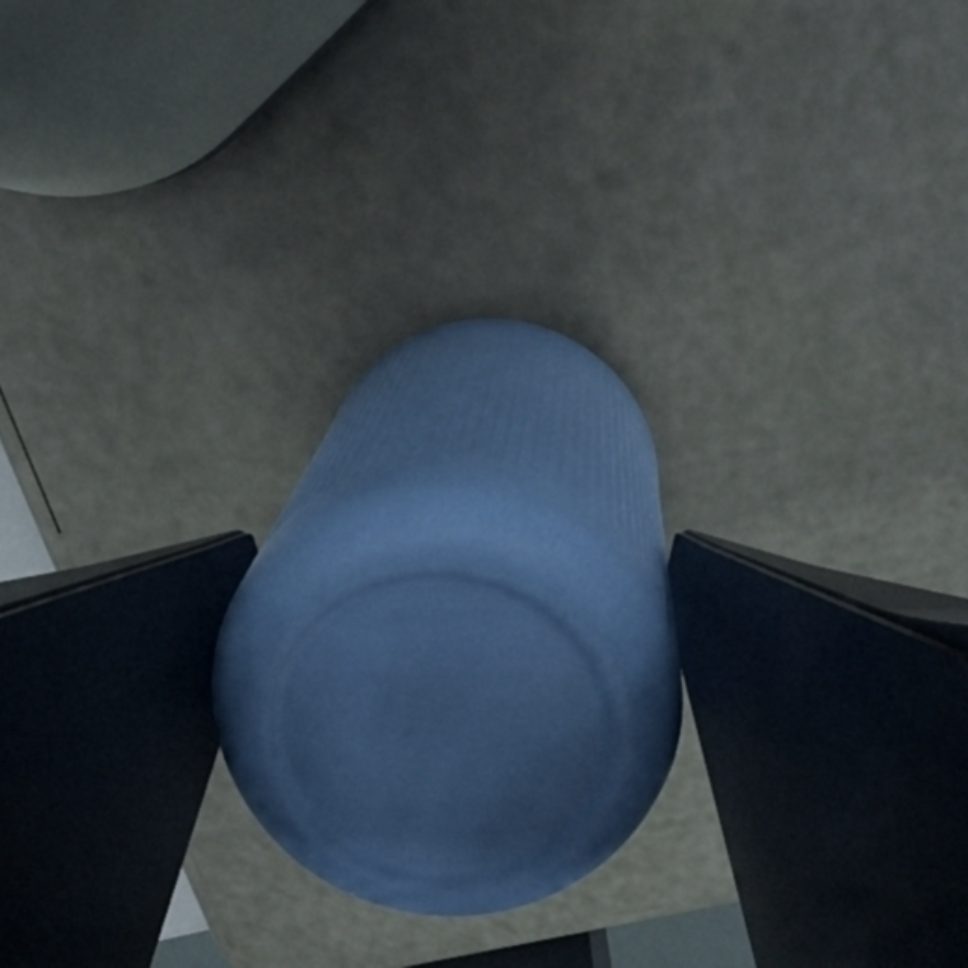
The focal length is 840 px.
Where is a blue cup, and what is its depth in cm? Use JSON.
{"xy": [522, 726], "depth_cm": 9.6}
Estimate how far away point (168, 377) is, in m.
0.197
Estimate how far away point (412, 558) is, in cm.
9.1
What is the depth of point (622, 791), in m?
0.097
